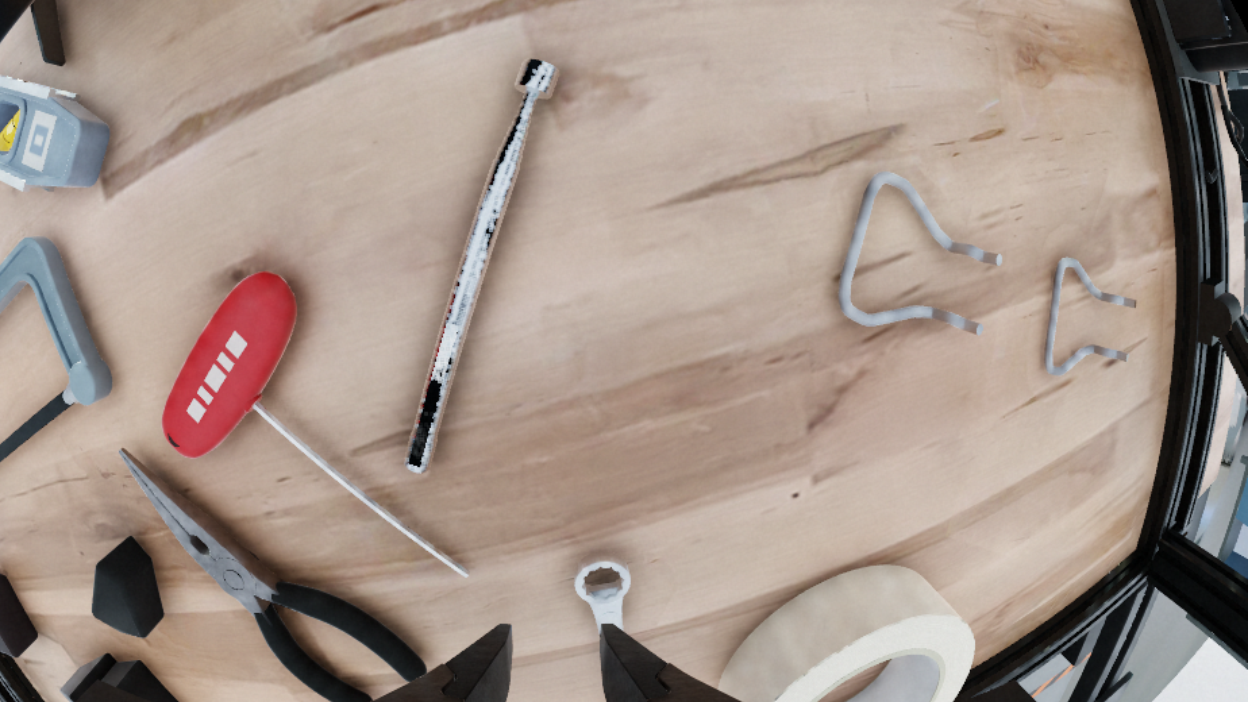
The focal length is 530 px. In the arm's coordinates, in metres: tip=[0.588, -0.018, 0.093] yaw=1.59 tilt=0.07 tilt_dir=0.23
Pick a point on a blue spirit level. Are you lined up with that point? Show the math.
Blue spirit level: pixel (39, 137)
Where the gripper would land: (554, 551)
Gap right in the picture ≈ -0.198 m
Gap up in the picture ≈ 0.165 m
Picture right, in the arm's axes = (cos(yaw), sin(yaw)) = (cos(1.59), sin(1.59)) = (-0.019, 1.000)
Picture up, in the arm's axes = (-sin(yaw), cos(yaw)) = (-1.000, -0.019)
Move = gap right × picture right + gap up × picture up = -0.198 × (-0.019, 1.000) + 0.165 × (-1.000, -0.019) = (-0.161, -0.201) m
New position = tip + move = (0.588, -0.018) + (-0.161, -0.201) = (0.427, -0.219) m
Length of the move = √((-0.161)² + (-0.201)²) = 0.258 m
Lined up (within 0.02 m)? 0.258 ≥ 0.02, so no
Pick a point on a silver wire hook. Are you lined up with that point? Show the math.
Silver wire hook: pixel (1059, 272)
Where the gripper would land: (554, 551)
Gap right in the picture ≈ 0.217 m
Gap up in the picture ≈ 0.109 m
Picture right, in the arm's axes = (cos(yaw), sin(yaw)) = (cos(1.59), sin(1.59)) = (-0.019, 1.000)
Picture up, in the arm's axes = (-sin(yaw), cos(yaw)) = (-1.000, -0.019)
Move = gap right × picture right + gap up × picture up = 0.217 × (-0.019, 1.000) + 0.109 × (-1.000, -0.019) = (-0.113, 0.215) m
New position = tip + move = (0.588, -0.018) + (-0.113, 0.215) = (0.475, 0.197) m
Length of the move = √((-0.113)² + 0.215²) = 0.243 m
Lined up (within 0.02 m)? 0.243 ≥ 0.02, so no
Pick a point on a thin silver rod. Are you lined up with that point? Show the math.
Thin silver rod: pixel (449, 347)
Where the gripper would land: (554, 551)
Gap right in the picture ≈ -0.030 m
Gap up in the picture ≈ 0.076 m
Picture right, in the arm's axes = (cos(yaw), sin(yaw)) = (cos(1.59), sin(1.59)) = (-0.019, 1.000)
Picture up, in the arm's axes = (-sin(yaw), cos(yaw)) = (-1.000, -0.019)
Move = gap right × picture right + gap up × picture up = -0.030 × (-0.019, 1.000) + 0.076 × (-1.000, -0.019) = (-0.075, -0.031) m
New position = tip + move = (0.588, -0.018) + (-0.075, -0.031) = (0.513, -0.049) m
Length of the move = √((-0.075)² + (-0.031)²) = 0.081 m
Lined up (within 0.02 m)? 0.081 ≥ 0.02, so no
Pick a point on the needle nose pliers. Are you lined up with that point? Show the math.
Needle nose pliers: pixel (246, 578)
Where the gripper would land: (554, 551)
Gap right in the picture ≈ -0.119 m
Gap up in the picture ≈ -0.013 m
Picture right, in the arm's axes = (cos(yaw), sin(yaw)) = (cos(1.59), sin(1.59)) = (-0.019, 1.000)
Picture up, in the arm's axes = (-sin(yaw), cos(yaw)) = (-1.000, -0.019)
Move = gap right × picture right + gap up × picture up = -0.119 × (-0.019, 1.000) + (-0.013) × (-1.000, -0.019) = (0.015, -0.119) m
New position = tip + move = (0.588, -0.018) + (0.015, -0.119) = (0.603, -0.137) m
Length of the move = √(0.015² + (-0.119)²) = 0.120 m
Lined up (within 0.02 m)? 0.120 ≥ 0.02, so no
